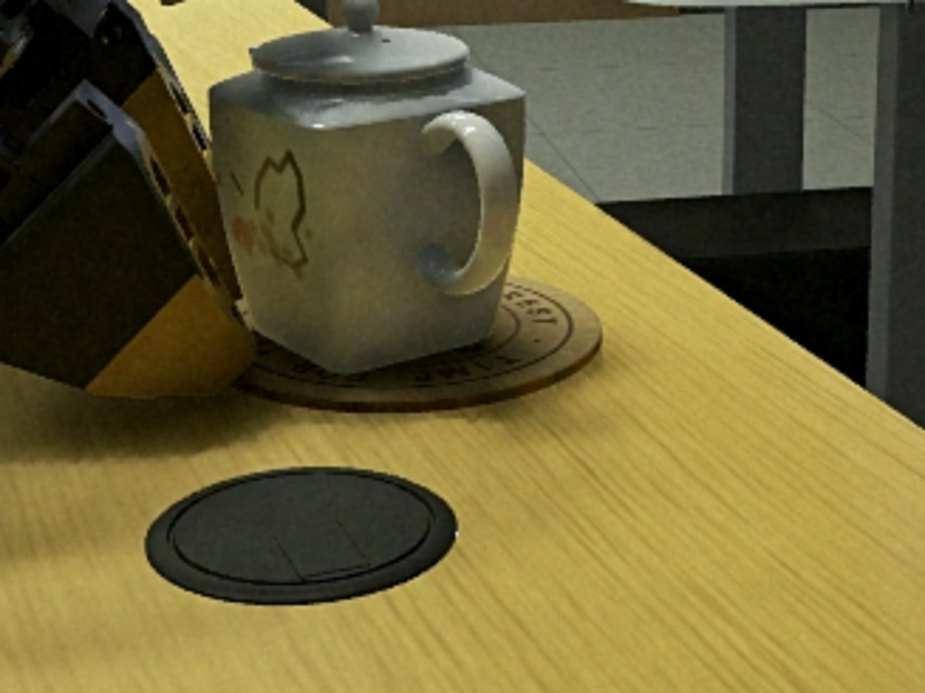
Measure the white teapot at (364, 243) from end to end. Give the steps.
Physical size ≈ 6.8 cm
Edge pixels: (363, 370), (366, 82)
Size in pixels = sqrt((366 - 363)^2 + (370 - 82)^2) = 288 px
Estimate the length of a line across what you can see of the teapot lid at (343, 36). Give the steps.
Physical size ≈ 4.3 cm
Edge pixels: (277, 36), (454, 36)
Size in pixels = 454 - 277 = 177 px
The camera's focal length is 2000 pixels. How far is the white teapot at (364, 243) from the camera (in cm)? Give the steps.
Distance from the camera = focal length * physical size / size in pixels = 2000 * 6.8 / 288 = 47.2 cm
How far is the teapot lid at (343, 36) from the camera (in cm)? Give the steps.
Distance from the camera = focal length * physical size / size in pixels = 2000 * 4.3 / 177 = 48.6 cm
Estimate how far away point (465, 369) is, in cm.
47.4
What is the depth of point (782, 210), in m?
1.816
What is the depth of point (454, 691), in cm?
33.6
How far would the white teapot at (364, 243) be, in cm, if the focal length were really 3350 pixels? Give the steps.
Distance from the camera = focal length * physical size / size in pixels = 3350 * 6.8 / 288 = 79.1 cm
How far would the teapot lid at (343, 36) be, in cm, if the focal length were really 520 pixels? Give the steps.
Distance from the camera = focal length * physical size / size in pixels = 520 * 4.3 / 177 = 12.6 cm
